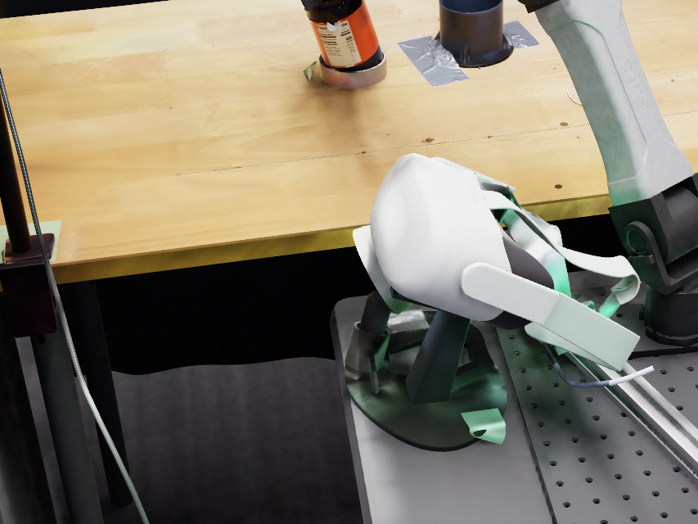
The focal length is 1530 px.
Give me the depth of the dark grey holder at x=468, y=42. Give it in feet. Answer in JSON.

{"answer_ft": 6.2}

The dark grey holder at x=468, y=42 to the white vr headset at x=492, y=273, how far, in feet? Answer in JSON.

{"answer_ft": 2.3}

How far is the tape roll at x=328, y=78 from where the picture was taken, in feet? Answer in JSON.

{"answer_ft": 6.2}

